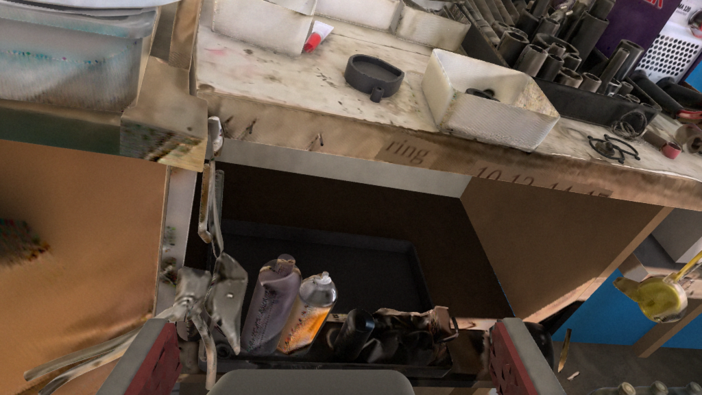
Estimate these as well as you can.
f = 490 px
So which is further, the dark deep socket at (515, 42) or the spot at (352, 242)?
spot at (352, 242)

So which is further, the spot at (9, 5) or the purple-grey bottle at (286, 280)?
purple-grey bottle at (286, 280)

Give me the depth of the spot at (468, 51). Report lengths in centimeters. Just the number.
62

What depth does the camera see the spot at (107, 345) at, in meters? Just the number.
0.48

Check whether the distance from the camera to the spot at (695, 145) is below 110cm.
yes

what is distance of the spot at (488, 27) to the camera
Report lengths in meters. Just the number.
0.62

